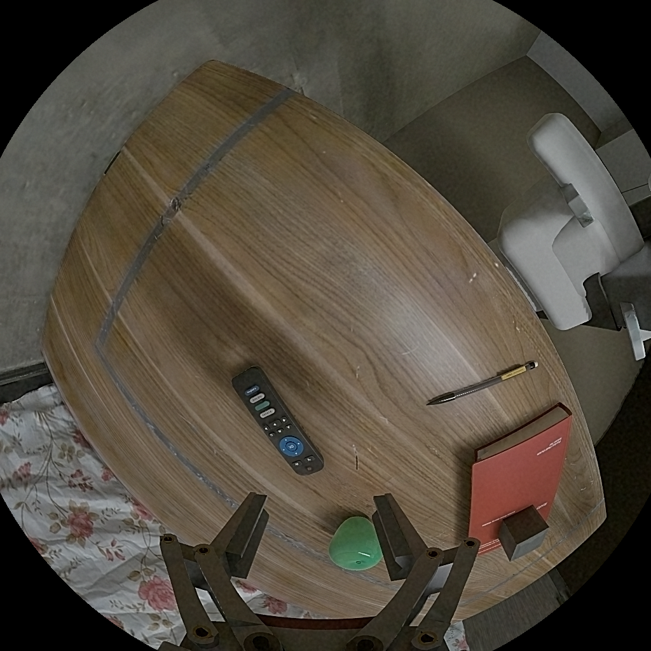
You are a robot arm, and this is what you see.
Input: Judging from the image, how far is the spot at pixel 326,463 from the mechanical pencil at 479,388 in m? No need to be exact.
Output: around 0.20 meters
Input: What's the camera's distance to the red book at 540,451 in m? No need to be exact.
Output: around 0.20 meters
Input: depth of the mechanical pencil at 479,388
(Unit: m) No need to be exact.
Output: around 0.23 meters
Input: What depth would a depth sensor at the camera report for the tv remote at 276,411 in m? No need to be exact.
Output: around 0.25 meters
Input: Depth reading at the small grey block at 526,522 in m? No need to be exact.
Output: around 0.19 meters
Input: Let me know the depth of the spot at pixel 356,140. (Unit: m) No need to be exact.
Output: around 0.23 meters
